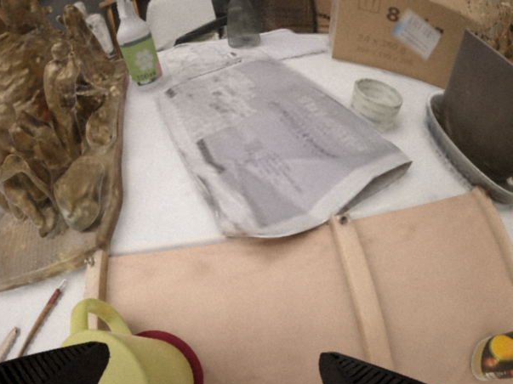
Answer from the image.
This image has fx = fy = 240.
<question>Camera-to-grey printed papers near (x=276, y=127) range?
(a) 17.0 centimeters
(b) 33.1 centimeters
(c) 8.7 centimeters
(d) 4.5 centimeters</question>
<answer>b</answer>
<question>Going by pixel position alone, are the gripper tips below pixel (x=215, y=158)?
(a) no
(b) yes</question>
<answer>b</answer>
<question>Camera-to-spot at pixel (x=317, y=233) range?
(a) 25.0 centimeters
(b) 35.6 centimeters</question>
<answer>a</answer>
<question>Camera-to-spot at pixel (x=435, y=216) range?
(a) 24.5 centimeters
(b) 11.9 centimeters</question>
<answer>a</answer>
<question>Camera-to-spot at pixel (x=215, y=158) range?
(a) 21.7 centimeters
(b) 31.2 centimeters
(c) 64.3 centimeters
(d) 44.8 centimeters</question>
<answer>b</answer>
